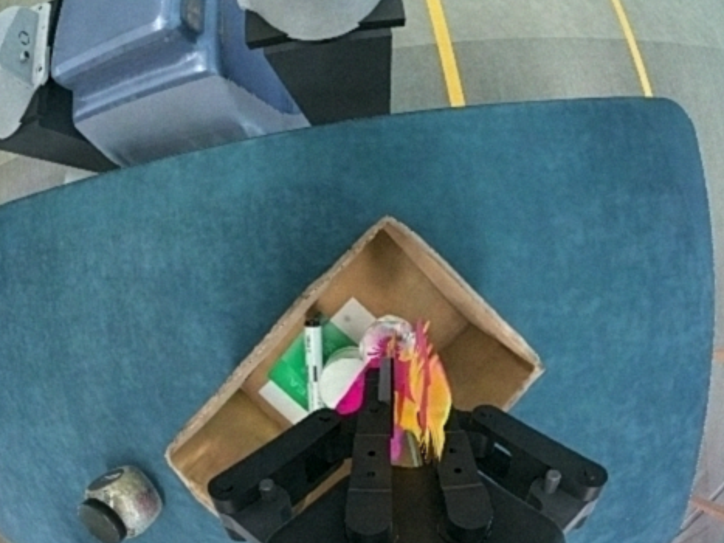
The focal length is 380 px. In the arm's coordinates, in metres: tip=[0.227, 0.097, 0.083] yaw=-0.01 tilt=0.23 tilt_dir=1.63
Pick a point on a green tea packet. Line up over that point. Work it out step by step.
Green tea packet: at (292, 374)
Going straight down, the gripper lands at: (396, 335)
Offset right in the picture ≈ -0.098 m
Offset up in the picture ≈ -0.064 m
Picture right, in the arm's axes = (cos(yaw), sin(yaw)) = (cos(-0.01), sin(-0.01)) = (1.000, -0.010)
Picture up, in the arm's axes = (-sin(yaw), cos(yaw)) = (0.010, 1.000)
Move = offset right × picture right + offset up × picture up = -0.098 × (1.000, -0.010) + (-0.064) × (0.010, 1.000) = (-0.099, -0.063) m
Target = tip + move = (0.227, 0.097) + (-0.099, -0.063) = (0.128, 0.034) m
Length of the move = √((-0.099)² + (-0.063)²) = 0.117 m
Lined up before moving (within 0.02 m)? 0.117 ≥ 0.02, so no
